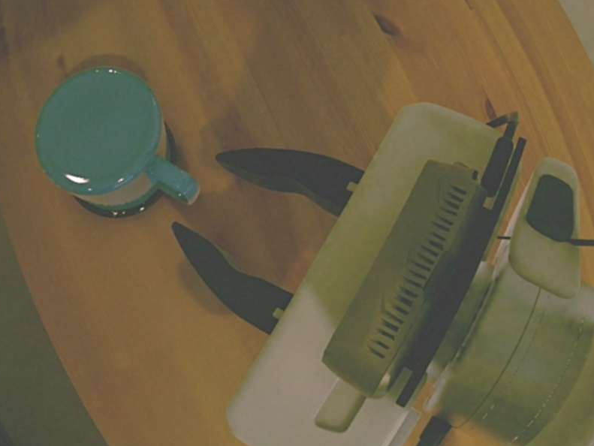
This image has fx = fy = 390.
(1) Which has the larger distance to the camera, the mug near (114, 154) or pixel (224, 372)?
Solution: pixel (224, 372)
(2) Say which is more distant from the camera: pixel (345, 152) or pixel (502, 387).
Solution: pixel (345, 152)
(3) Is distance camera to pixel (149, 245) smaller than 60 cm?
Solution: yes
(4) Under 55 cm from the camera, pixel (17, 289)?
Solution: yes
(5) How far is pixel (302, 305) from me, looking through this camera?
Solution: 18.0 cm
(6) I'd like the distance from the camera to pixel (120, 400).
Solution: 26.0 cm
